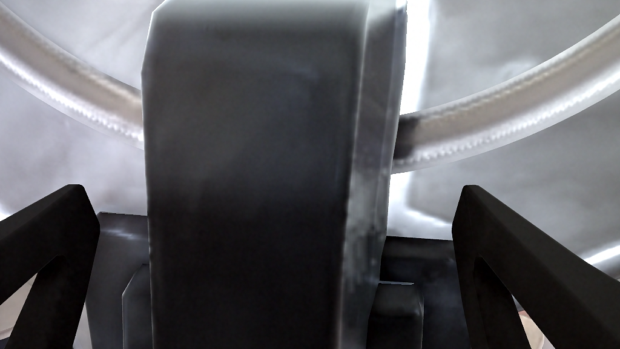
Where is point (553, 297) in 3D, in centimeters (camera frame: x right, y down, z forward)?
(3.3, 1.7, 6.4)

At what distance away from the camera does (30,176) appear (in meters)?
0.14

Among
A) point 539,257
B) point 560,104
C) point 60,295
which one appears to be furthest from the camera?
point 560,104

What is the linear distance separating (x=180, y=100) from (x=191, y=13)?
0.01 m

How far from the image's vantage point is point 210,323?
0.271 ft

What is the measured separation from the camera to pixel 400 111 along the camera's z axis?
0.12 metres

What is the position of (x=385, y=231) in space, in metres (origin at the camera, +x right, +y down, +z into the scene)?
(0.021, 0.016, 0.128)

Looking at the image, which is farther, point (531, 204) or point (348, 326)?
point (531, 204)

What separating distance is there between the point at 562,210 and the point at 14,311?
0.33 metres

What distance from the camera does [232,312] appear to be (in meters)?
0.08

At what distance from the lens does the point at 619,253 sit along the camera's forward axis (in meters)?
0.13

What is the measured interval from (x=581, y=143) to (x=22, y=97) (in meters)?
0.15

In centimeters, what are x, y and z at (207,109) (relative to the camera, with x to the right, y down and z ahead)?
(-1.6, -1.0, 7.1)

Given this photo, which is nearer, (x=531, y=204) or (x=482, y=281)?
(x=482, y=281)

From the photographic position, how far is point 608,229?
126 mm

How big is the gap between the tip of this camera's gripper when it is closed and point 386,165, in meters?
0.03

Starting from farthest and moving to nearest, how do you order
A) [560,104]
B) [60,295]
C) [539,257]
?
1. [560,104]
2. [60,295]
3. [539,257]

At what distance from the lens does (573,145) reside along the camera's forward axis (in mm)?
119

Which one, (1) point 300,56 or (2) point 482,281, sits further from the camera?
(2) point 482,281

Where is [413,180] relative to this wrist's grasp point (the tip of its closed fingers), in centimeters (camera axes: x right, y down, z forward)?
(3.5, -0.5, 2.2)

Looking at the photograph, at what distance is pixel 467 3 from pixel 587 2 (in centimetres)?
2.8

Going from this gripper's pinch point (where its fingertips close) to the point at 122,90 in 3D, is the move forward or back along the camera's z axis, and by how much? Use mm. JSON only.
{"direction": "forward", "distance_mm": 23}

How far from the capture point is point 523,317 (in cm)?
48.2

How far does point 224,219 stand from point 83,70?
0.08 meters

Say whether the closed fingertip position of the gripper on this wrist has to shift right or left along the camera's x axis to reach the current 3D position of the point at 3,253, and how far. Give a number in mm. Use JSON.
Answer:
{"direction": "left", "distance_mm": 41}

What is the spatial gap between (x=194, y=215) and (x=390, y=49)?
5.3 cm

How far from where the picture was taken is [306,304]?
8.0cm
